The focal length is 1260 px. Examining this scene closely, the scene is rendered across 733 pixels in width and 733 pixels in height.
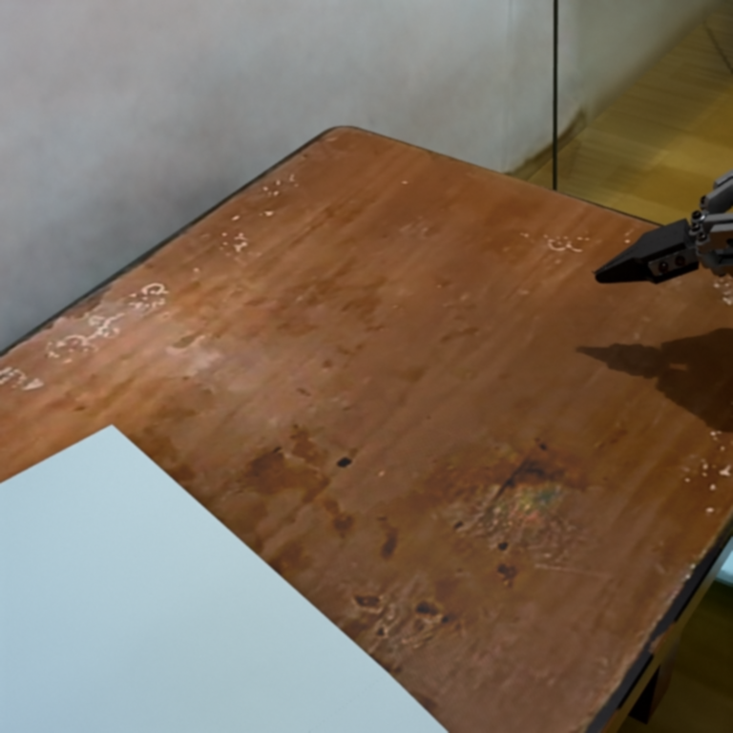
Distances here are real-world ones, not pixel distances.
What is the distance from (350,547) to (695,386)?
23.6 centimetres

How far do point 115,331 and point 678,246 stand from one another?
0.340m

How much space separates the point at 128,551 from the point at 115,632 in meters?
0.051

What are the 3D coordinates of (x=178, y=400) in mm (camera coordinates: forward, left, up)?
(728, 109, -20)

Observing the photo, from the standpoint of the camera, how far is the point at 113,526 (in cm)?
64.0

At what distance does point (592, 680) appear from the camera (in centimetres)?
57.5

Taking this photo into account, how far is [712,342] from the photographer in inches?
30.21

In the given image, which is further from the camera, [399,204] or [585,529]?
[399,204]

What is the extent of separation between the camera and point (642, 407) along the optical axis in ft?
2.366

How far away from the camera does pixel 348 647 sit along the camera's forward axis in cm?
58.1

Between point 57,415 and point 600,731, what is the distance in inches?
13.78

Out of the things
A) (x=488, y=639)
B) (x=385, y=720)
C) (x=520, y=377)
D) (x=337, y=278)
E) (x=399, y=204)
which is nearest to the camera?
(x=385, y=720)

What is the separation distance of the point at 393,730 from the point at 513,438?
8.08 inches

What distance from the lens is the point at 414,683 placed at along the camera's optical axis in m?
0.574

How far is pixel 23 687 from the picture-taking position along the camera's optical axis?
0.563 metres

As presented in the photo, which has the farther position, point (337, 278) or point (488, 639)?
point (337, 278)

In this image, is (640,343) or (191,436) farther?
(640,343)

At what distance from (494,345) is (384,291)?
8.8cm

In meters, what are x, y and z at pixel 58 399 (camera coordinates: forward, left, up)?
(0.729, 0.178, -0.019)

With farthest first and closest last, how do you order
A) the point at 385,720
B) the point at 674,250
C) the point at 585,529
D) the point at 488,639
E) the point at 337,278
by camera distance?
1. the point at 337,278
2. the point at 674,250
3. the point at 585,529
4. the point at 488,639
5. the point at 385,720

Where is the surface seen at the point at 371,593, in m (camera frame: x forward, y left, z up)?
(0.615, -0.003, -0.111)

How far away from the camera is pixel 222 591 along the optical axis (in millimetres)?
607

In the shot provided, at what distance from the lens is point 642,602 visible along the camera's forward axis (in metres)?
0.610
